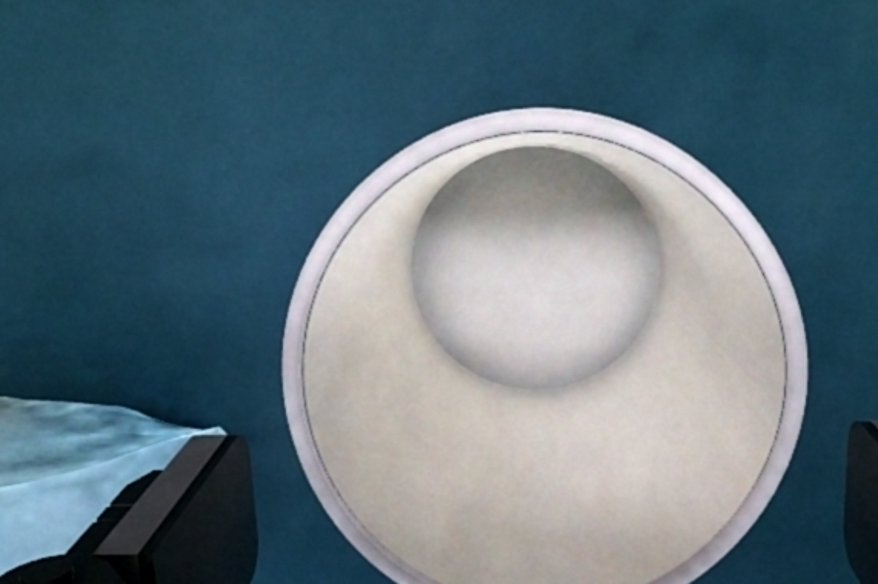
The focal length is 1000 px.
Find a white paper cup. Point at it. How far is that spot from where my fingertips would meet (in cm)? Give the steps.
Where the fingertips would meet: pixel (544, 472), depth ≈ 15.0 cm
White paper cup: pixel (494, 372), depth ≈ 21.8 cm
Ahead = object depth − fingertip depth = 21.8 − 15.0 = 6.8 cm
Right of the fingertips ≈ -0.7 cm
Down from the fingertips ≈ -0.9 cm
Total distance = √(ahead² + right² + down²) = √(6.8² + (-0.7)² + (-0.9)²) = 6.9 cm
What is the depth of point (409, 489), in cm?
16.5
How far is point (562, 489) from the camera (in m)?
0.179
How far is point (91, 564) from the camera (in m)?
0.104
